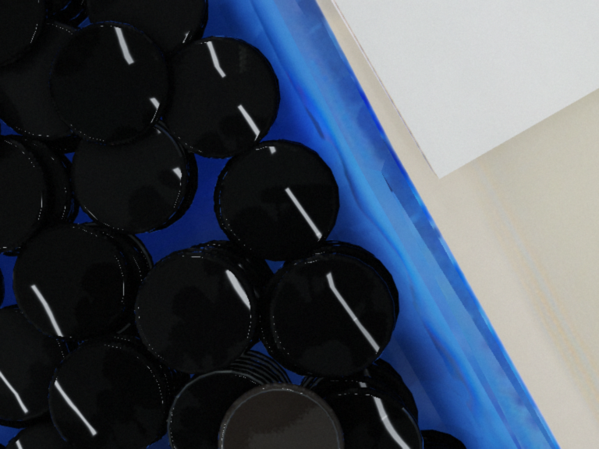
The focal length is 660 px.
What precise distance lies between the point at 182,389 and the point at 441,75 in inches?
4.64

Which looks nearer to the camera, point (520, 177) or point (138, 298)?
point (138, 298)

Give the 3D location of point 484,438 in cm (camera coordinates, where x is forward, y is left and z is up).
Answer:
(19.9, -5.6, -6.5)

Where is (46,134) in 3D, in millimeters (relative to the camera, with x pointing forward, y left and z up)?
(203, 78, 28)

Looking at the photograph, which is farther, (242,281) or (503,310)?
(503,310)

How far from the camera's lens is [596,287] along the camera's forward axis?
218mm

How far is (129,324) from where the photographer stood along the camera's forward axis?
0.675 ft

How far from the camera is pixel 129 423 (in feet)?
0.648

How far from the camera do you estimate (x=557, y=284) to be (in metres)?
0.218

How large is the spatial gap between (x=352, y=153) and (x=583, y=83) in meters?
0.066

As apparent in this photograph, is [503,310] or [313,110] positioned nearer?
[313,110]

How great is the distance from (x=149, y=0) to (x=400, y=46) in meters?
0.076

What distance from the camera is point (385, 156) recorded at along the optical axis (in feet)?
0.594

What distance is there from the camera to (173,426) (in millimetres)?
197

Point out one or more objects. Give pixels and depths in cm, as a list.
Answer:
- black cover [295,193]: 19.9 cm

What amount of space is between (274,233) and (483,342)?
0.223 feet

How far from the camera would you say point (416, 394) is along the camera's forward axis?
0.223 meters

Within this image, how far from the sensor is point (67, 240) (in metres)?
0.200
